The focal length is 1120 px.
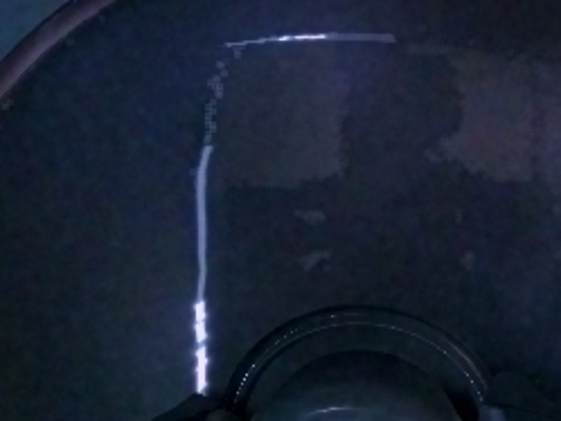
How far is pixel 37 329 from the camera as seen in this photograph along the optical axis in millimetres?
136

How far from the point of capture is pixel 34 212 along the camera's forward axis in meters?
0.131

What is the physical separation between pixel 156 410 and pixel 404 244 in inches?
1.43

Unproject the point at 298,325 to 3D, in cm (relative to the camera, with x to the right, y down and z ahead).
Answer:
(0.2, 1.3, 12.6)

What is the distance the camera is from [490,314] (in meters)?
0.124

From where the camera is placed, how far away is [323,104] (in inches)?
4.74

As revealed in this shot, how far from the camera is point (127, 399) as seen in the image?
0.444 ft

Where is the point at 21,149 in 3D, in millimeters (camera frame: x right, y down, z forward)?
(-29, -7, 130)

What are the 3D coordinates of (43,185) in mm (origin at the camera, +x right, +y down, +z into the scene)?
(-26, -3, 130)

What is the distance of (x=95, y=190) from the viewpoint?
12.8 cm

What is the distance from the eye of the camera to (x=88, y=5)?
12.8cm

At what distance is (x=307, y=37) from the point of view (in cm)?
11.9

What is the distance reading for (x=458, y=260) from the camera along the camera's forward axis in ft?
0.402
